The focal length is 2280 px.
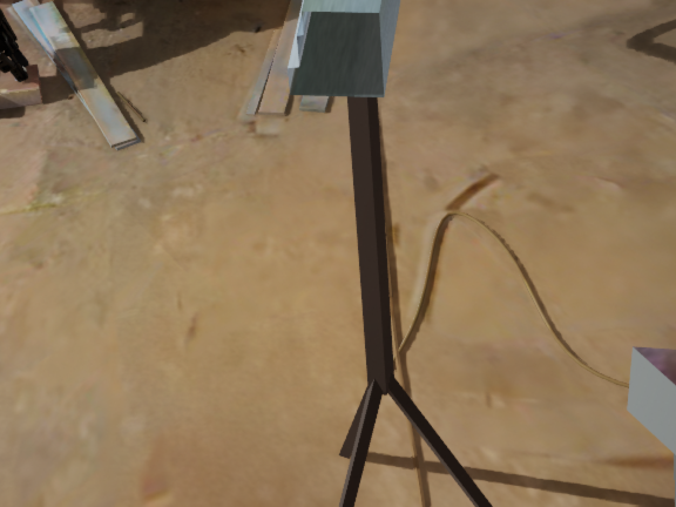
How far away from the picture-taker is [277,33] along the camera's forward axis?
4.367 meters

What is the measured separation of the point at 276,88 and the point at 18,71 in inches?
18.80

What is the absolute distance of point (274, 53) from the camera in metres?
4.321

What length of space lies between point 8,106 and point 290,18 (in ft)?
1.875

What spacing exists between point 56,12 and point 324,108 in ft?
2.042

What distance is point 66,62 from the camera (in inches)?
170.18

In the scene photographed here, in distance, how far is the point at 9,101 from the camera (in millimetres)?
4235

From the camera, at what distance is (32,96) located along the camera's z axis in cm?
423.4

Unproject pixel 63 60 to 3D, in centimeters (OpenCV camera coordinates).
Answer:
(-52.0, -36.6, 432.9)

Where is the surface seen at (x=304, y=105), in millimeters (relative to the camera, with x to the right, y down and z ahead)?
(-61, -272, 4190)

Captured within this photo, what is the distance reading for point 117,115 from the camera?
4.192 meters

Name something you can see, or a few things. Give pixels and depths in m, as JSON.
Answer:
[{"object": "flat bar", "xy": [60, 41], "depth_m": 4.374}, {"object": "narrow bar", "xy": [261, 83], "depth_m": 4.252}]

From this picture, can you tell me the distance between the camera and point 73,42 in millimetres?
4369

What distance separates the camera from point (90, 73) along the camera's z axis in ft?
14.085

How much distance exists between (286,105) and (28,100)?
48.2cm
